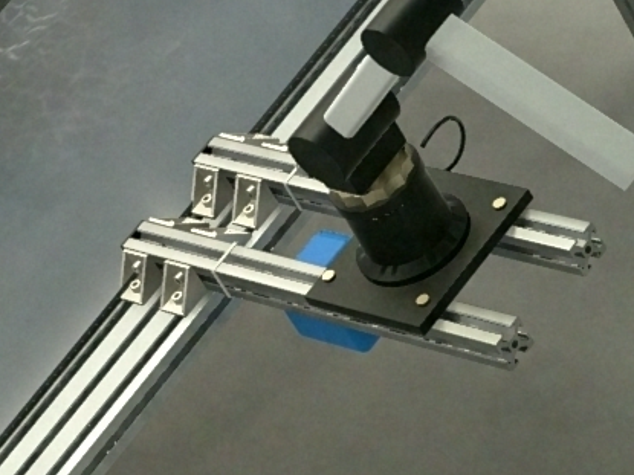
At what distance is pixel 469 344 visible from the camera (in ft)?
9.45

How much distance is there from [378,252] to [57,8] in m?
0.64

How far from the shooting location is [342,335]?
3047mm

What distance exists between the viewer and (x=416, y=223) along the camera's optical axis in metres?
2.91

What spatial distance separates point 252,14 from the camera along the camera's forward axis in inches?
130.90

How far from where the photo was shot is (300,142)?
2865mm

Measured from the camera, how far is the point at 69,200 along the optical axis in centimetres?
325.6

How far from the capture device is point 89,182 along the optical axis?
3.26 m

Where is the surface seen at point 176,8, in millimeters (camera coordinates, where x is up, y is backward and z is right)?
(196, -3383, -120)

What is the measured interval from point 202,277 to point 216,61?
26.5 centimetres

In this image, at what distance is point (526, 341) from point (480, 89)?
0.882 feet

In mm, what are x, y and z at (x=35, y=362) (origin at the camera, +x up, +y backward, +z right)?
(-99, -3122, -222)

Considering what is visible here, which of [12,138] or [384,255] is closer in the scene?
[384,255]

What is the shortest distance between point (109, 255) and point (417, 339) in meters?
0.35

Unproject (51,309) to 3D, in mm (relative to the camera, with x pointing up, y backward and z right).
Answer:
(-58, -3163, -213)

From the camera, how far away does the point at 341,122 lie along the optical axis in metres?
2.84

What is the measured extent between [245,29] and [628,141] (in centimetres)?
71.7

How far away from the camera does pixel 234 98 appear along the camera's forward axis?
3252mm

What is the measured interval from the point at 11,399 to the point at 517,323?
456 mm
